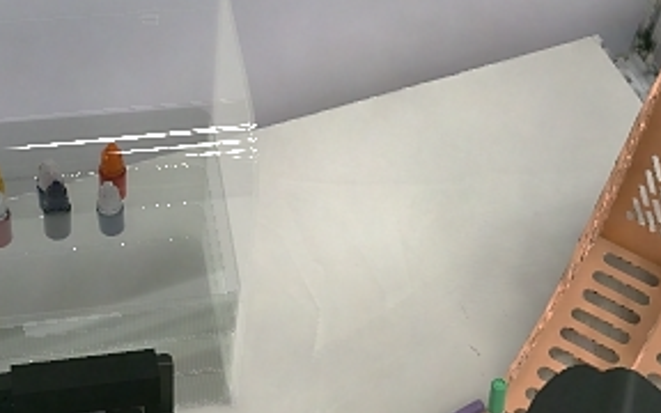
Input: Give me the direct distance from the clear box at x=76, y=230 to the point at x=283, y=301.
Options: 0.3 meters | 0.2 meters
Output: 0.3 meters
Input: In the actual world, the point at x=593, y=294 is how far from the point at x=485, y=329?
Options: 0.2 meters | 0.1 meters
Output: 0.1 meters
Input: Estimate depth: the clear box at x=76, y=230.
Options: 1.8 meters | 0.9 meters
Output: 0.9 meters
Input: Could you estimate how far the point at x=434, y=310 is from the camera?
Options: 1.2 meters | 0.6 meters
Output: 1.2 meters
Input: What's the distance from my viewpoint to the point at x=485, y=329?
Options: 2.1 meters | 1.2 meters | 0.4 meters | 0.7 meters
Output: 1.2 meters
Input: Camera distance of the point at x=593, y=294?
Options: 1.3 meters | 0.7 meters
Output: 1.3 meters
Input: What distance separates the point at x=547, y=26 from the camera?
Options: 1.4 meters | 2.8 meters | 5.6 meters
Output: 1.4 meters
